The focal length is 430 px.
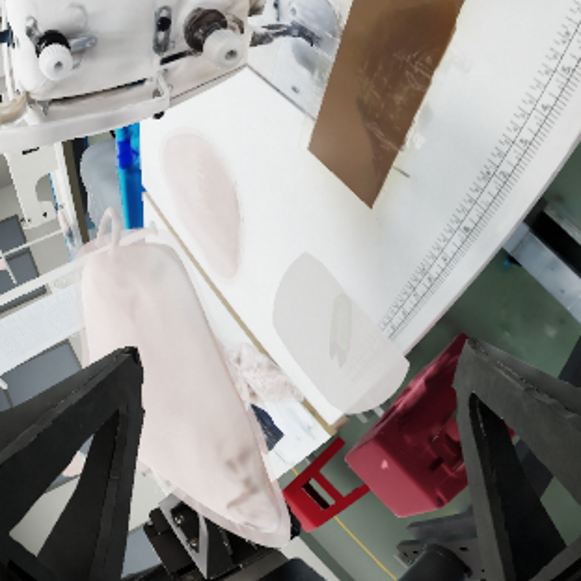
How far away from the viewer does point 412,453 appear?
1.097m

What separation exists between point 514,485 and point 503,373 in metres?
0.029

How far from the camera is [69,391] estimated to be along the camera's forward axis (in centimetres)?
7.3

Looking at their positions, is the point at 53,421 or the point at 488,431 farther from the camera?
the point at 488,431

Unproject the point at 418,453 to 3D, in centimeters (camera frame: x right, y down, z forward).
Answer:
(34.4, 46.0, 109.9)

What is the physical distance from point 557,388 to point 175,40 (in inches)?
8.91

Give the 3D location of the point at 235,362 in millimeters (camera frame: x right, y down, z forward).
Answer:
(-91, 121, 707)

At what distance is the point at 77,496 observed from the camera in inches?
3.17

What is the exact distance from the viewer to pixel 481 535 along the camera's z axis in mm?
80

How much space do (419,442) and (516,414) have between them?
116.6 cm

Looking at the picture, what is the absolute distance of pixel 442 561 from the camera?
39.1cm

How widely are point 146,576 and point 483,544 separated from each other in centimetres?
32.7

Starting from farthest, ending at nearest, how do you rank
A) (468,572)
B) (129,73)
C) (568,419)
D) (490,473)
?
1. (468,572)
2. (129,73)
3. (490,473)
4. (568,419)

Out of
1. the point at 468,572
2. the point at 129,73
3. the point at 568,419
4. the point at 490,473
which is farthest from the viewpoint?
the point at 468,572

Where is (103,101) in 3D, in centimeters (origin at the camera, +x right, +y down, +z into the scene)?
(-9.9, -9.5, 19.3)

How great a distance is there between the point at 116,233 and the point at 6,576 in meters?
0.165

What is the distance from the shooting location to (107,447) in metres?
0.088

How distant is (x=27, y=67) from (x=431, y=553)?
21.73 inches

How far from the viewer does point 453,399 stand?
3.909 ft

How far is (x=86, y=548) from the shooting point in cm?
7.4

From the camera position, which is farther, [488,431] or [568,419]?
[488,431]

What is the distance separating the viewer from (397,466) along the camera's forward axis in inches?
42.92
